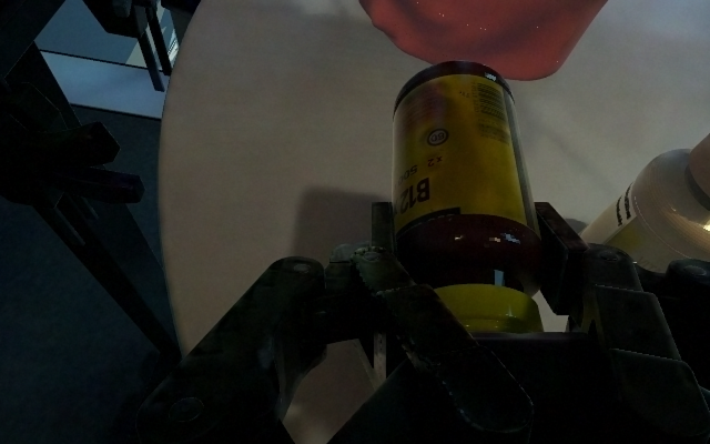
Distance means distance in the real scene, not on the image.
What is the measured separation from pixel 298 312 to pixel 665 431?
7.2cm

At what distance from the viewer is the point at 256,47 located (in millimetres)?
324

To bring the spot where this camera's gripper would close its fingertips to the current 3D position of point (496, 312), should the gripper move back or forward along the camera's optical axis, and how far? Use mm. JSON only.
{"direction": "back", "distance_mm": 48}

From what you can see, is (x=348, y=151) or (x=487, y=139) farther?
(x=348, y=151)

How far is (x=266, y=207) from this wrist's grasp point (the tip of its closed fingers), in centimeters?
12.1

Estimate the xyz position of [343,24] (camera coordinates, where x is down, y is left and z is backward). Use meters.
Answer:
(-0.145, 0.009, -0.347)

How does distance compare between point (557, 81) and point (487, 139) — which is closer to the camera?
point (487, 139)

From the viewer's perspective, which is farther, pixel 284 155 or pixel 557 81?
pixel 557 81

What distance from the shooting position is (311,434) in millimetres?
199

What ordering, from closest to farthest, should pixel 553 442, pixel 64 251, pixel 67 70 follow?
1. pixel 553 442
2. pixel 64 251
3. pixel 67 70

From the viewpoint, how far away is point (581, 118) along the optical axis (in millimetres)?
322

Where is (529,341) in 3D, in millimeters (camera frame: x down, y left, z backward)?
(24, -35, -95)

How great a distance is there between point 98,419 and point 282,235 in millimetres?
1159

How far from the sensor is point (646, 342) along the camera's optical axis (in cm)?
8.5

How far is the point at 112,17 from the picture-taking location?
0.465 m

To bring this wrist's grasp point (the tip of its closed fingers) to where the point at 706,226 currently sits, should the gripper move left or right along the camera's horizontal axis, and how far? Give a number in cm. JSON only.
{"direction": "right", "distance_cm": 10.1}

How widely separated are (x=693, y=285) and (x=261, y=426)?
0.102 metres

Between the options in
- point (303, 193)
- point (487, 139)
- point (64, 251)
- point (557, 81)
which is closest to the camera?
point (487, 139)

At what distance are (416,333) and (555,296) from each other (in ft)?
0.225

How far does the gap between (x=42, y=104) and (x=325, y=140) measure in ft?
0.694

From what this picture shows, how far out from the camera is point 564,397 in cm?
8.1

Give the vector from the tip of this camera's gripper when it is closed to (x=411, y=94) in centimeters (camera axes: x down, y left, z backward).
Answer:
(-4.9, 1.5, -0.8)

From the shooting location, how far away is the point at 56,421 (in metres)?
1.125

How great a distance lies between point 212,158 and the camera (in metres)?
0.270

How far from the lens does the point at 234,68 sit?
0.311m

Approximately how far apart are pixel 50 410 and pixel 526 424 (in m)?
1.377

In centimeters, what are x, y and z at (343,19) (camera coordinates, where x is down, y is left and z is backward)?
(-15.0, 0.9, -35.1)
